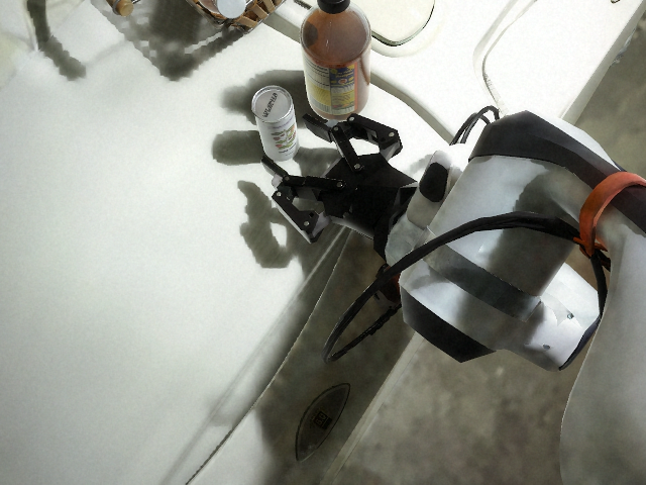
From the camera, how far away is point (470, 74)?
0.785 metres

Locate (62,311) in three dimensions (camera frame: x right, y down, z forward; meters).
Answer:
(-0.274, 0.072, 0.702)

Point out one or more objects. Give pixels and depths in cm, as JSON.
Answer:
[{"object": "amber bottle", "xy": [327, 36], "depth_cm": 62.1}, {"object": "small white can", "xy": [277, 135], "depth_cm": 69.0}]

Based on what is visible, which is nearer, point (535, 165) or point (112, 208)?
point (535, 165)

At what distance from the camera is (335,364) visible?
717 millimetres

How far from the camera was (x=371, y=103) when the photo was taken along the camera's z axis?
761mm

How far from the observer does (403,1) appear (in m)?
0.788

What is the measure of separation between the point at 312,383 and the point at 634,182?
434mm

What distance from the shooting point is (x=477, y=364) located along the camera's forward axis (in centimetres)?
156.4

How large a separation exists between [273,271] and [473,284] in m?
0.298

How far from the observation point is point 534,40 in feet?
2.680

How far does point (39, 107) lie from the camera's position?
0.783 metres

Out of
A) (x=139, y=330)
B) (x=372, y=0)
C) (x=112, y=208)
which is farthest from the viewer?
(x=372, y=0)

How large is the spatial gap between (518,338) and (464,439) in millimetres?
1113

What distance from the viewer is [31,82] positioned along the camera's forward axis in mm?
794

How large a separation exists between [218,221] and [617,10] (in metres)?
0.583

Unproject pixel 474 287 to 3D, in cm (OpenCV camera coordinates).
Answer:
(10.2, 3.0, 44.8)

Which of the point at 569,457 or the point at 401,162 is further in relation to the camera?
the point at 401,162
